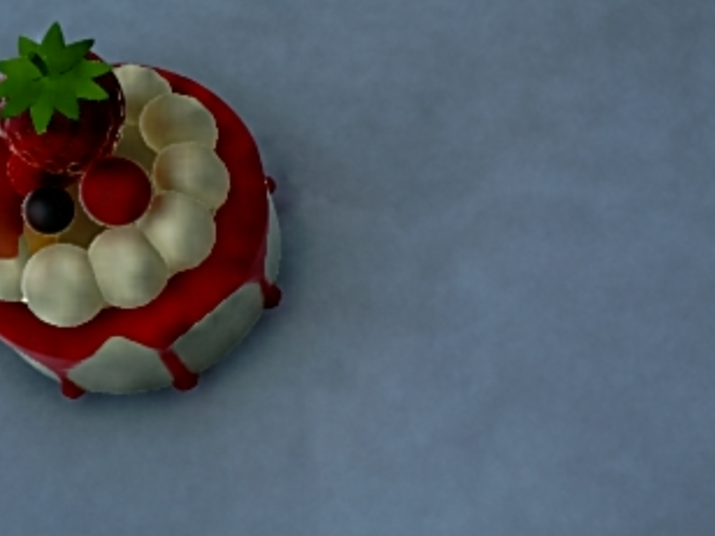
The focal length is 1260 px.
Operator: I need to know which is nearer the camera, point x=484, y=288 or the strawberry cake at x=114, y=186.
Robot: the strawberry cake at x=114, y=186
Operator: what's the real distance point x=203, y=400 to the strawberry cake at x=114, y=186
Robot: around 57 millimeters
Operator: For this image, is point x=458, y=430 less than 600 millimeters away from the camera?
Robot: yes
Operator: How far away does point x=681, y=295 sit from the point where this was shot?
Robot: around 274 millimeters
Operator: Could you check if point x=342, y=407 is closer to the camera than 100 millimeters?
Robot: no
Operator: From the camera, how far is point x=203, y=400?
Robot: around 273 millimeters
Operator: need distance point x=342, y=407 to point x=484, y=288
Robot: around 40 millimeters
